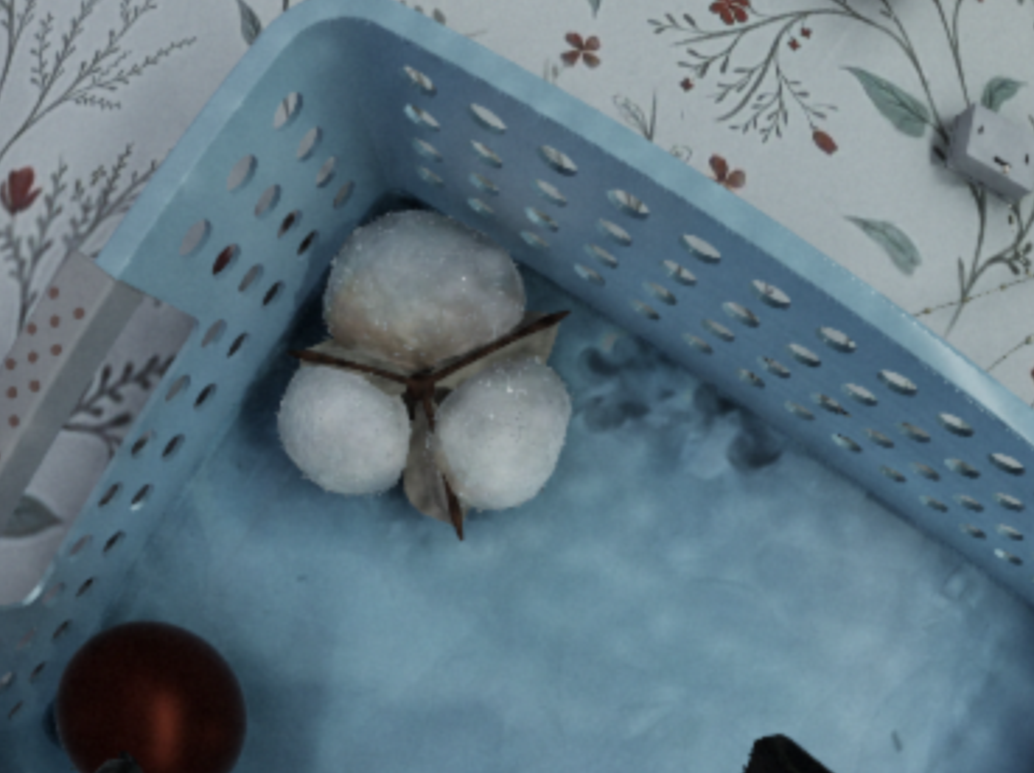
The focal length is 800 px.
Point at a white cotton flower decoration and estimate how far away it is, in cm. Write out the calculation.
Pixel: (430, 348)
Opposite edges: (379, 495), (504, 246)
Size in pixels = sqrt((504 - 379)**2 + (495 - 246)**2) = 279 px
Real size ~ 6.5 cm
Distance = focal length * real size / size in pixels = 800 * 6.5 / 279 = 18.6 cm
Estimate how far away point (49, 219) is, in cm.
21.9
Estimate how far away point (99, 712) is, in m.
0.15
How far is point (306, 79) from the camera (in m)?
0.14
